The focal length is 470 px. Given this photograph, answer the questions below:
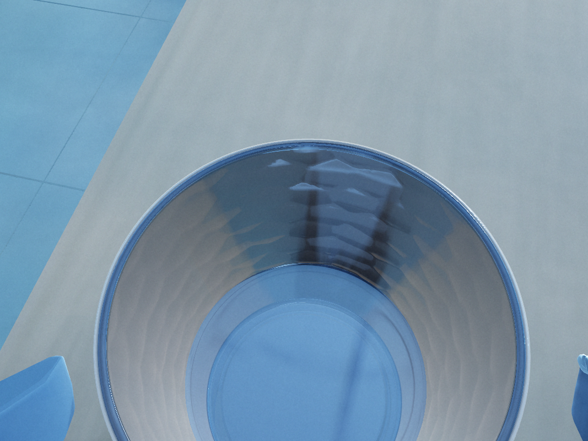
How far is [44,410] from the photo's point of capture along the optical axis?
0.069m

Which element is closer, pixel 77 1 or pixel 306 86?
pixel 306 86

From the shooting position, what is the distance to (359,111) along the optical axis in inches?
9.33

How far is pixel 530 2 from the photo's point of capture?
278 millimetres

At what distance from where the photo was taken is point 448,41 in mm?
262

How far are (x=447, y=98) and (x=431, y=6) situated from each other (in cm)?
7.2

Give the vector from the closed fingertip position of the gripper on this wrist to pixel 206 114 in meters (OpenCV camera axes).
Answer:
(-0.049, -0.081, 0.158)

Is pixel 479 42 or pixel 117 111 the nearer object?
pixel 479 42

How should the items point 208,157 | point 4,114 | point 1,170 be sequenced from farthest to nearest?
point 4,114
point 1,170
point 208,157

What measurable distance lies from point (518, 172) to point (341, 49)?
0.113 meters

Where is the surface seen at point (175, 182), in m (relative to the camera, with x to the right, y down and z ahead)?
(-0.054, -0.017, 0.216)

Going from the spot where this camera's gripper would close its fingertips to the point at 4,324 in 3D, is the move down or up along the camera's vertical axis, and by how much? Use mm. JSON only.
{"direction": "down", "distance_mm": 181}

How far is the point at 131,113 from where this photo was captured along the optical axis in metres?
0.237

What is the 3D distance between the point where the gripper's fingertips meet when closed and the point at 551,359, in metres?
0.137

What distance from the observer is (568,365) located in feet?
0.578

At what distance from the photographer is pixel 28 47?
1.337 metres

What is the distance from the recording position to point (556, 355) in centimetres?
17.8

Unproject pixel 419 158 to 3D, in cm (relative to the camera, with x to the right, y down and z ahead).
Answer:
(5.9, -2.9, 22.3)

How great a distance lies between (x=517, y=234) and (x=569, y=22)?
0.150 metres

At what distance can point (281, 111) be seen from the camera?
0.237 meters

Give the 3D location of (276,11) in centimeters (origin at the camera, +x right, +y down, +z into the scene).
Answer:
(-1.0, -12.2, 27.4)

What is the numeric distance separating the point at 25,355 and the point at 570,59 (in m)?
0.296

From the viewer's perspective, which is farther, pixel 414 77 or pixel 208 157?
pixel 414 77

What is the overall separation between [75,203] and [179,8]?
700 millimetres

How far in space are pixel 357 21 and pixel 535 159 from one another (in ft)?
0.409

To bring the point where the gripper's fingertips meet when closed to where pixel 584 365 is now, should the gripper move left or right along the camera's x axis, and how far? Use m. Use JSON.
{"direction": "right", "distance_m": 0.041}

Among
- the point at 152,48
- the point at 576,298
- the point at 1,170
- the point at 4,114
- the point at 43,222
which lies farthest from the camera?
the point at 152,48
